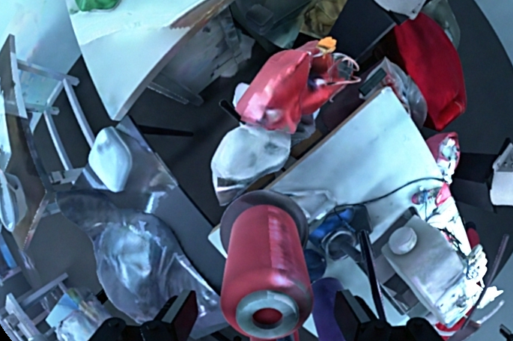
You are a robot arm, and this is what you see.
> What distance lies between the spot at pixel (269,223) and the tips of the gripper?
3.2 in
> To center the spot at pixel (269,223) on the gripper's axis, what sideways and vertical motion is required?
right 0.1 in / up 1.4 in
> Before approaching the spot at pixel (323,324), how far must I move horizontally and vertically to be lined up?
right 4.2 in / down 8.5 in
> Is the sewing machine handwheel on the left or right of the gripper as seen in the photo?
right
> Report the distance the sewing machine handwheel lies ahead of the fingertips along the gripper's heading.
10.2 in
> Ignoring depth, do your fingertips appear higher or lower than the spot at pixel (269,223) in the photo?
lower
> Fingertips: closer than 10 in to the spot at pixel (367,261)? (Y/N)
Y
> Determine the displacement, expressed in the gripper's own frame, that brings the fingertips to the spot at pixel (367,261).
right 5.5 in / down 1.9 in / forward 5.7 in
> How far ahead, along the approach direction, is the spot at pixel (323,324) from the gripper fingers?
8.3 in
